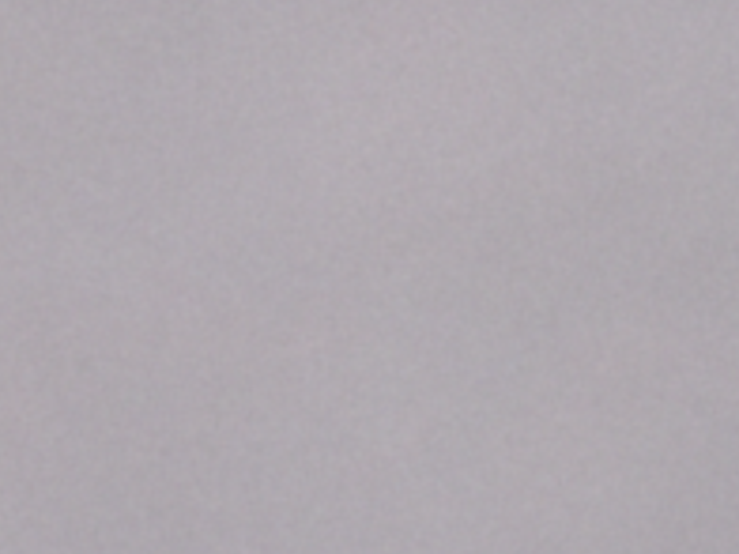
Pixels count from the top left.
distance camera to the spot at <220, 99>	348 millimeters.
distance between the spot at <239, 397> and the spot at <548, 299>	62 millimeters.
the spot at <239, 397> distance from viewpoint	362 millimeters.
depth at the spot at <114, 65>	352 millimeters.
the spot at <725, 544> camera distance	345 millimeters.
